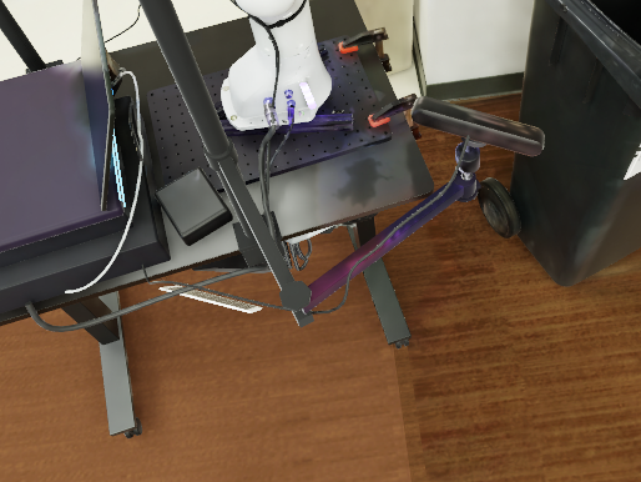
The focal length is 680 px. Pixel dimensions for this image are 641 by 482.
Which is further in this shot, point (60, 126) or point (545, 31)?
point (545, 31)

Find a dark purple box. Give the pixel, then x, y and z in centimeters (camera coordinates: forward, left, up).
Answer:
(10,194), at (118.6, 51.8, 8.0)

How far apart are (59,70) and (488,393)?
1.350 metres

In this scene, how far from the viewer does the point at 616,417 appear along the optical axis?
180.9cm

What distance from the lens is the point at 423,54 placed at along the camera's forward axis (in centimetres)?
230.7

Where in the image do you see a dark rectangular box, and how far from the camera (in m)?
(193,209), 1.260 m

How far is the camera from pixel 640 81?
112.3cm

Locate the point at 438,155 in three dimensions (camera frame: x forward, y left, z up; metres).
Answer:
(2.292, -0.405, 0.294)

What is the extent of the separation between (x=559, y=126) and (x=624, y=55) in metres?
0.394

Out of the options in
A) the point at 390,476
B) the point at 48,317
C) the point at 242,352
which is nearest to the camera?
the point at 390,476

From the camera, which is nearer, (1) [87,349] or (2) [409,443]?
(2) [409,443]

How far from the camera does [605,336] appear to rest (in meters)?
1.918

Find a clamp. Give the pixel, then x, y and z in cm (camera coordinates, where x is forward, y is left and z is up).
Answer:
[348, 46], at (145.6, -6.1, 42.2)

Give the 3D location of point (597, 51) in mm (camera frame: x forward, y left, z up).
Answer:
(1192, -509, 347)

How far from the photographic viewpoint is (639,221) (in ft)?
5.804

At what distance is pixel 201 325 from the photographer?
6.905 ft

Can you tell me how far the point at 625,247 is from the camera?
1.924 metres

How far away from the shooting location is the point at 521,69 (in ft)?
7.509

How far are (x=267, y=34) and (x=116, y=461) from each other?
131.4cm

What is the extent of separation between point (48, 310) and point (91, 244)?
158 mm
